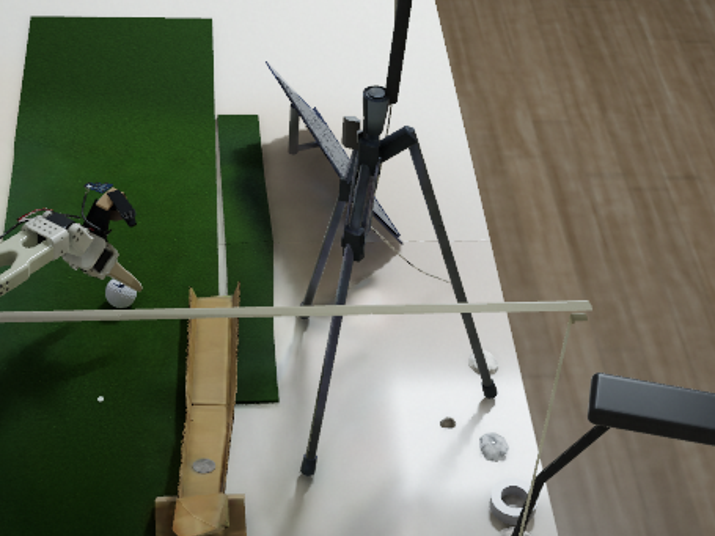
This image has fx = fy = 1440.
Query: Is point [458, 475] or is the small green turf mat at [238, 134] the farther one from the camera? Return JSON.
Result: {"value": "small green turf mat at [238, 134]"}
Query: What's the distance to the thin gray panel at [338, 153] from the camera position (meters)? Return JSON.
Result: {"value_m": 2.19}
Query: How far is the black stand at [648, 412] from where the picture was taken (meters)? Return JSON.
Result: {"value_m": 1.37}
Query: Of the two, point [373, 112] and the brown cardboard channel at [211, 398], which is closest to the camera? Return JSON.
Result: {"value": "point [373, 112]"}
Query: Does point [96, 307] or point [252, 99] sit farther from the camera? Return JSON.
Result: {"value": "point [252, 99]"}
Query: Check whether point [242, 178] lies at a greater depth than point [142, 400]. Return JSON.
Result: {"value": true}
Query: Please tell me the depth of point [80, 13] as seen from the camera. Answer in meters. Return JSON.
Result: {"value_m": 2.55}
